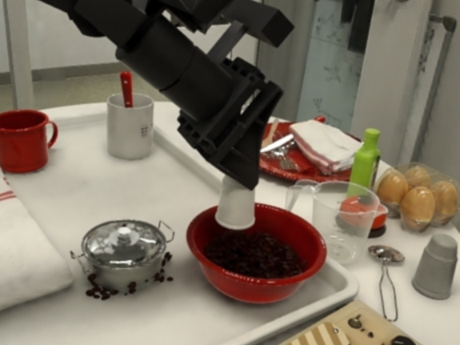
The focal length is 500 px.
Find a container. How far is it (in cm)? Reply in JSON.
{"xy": [236, 213], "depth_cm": 54.8}
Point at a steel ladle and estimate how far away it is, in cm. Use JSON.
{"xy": [399, 254], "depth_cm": 65.1}
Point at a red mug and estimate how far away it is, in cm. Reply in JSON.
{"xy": [26, 150], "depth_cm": 78.0}
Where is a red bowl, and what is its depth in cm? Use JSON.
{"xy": [276, 270], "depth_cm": 60.4}
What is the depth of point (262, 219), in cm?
64.9
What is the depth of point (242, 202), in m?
0.544
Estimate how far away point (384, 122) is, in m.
1.578
